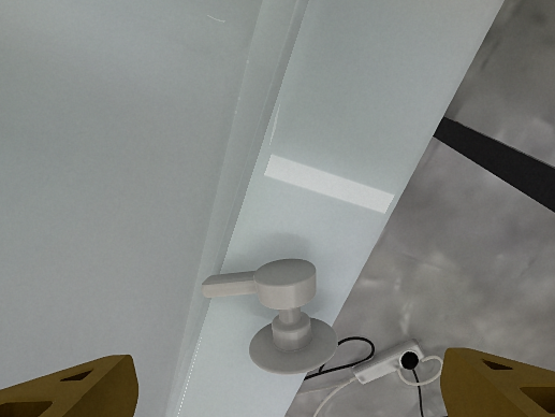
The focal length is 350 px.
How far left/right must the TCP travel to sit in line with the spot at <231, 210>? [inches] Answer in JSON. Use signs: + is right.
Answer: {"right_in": -1.1}
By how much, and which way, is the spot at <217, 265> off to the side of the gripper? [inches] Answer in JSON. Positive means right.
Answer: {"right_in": -1.4}
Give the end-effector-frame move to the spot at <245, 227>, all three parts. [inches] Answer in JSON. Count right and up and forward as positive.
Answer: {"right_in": -0.8, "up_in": 0.1, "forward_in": 3.1}
